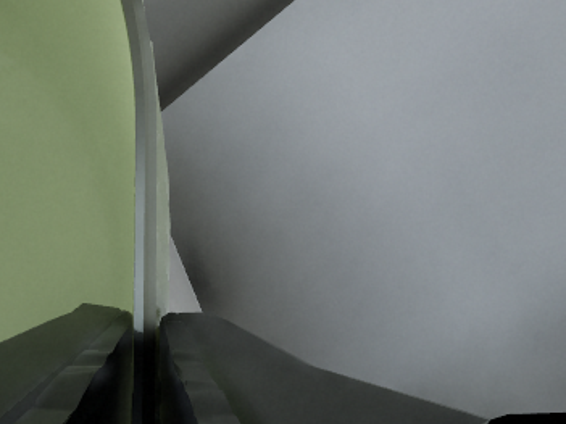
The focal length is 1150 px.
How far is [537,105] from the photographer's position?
0.344 m

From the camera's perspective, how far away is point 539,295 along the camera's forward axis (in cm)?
33.2

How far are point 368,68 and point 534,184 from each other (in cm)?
7.1

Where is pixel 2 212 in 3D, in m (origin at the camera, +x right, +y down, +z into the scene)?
(-0.035, 0.000, 0.142)

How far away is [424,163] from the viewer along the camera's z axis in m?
0.361

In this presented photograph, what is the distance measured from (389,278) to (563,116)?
71 millimetres

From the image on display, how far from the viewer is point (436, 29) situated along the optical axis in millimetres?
368

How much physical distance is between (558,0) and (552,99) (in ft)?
0.099

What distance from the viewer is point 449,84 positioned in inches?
14.23

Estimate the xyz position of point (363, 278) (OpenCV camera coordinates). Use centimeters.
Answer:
(2.5, 2.0, 36.4)

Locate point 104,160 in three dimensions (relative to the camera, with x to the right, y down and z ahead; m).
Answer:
(-0.021, -0.006, 0.132)

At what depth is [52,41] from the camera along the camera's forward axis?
0.439 ft

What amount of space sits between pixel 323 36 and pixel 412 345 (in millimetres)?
110

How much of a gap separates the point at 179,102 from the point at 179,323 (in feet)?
1.109

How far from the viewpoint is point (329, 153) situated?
38.1 centimetres

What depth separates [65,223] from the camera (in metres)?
0.137

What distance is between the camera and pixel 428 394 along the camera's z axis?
0.345 m
